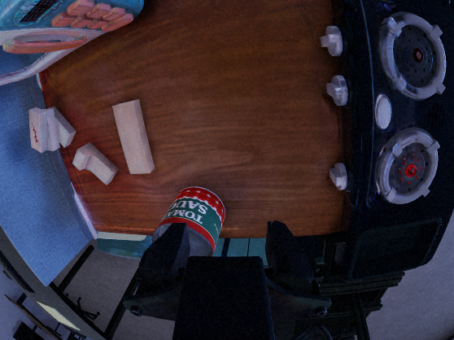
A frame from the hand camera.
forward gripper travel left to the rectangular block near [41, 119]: 0.109 meters
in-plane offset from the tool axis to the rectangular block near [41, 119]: left by 0.251 meters / up by 0.078 meters
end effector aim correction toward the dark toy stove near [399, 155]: right by 0.170 meters / up by 0.043 meters
